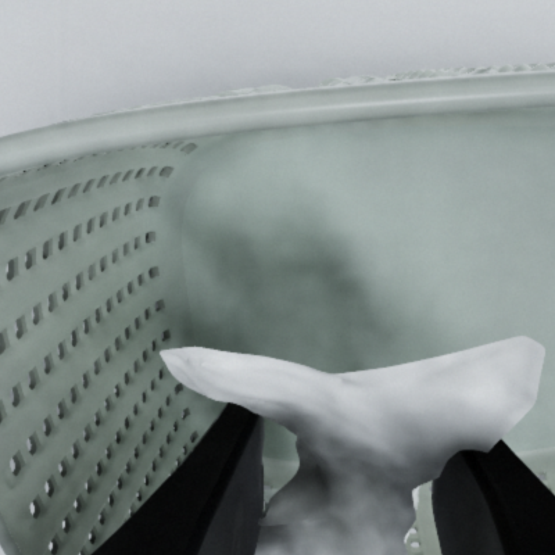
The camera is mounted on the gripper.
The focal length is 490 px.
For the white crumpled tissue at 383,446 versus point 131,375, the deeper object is point 131,375.
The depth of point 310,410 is 6.9 cm.
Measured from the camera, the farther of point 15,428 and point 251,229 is point 251,229.
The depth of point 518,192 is 13.1 cm.
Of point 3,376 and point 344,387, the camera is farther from point 3,376.
